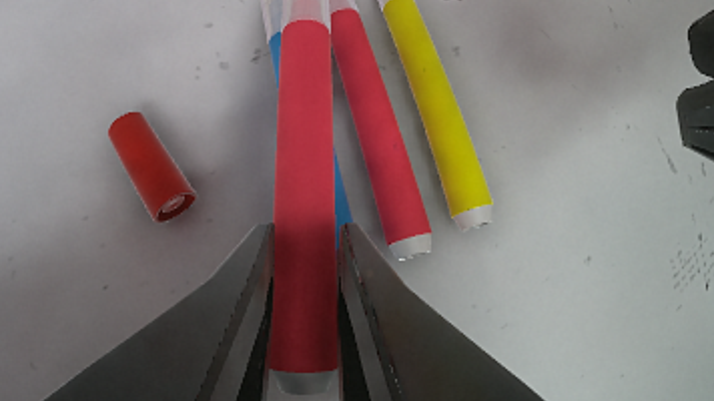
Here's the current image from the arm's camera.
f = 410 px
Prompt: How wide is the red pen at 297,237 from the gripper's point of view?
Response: 15 millimeters

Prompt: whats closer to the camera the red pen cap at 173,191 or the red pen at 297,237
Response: The red pen

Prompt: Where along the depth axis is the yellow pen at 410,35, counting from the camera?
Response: 155 millimeters

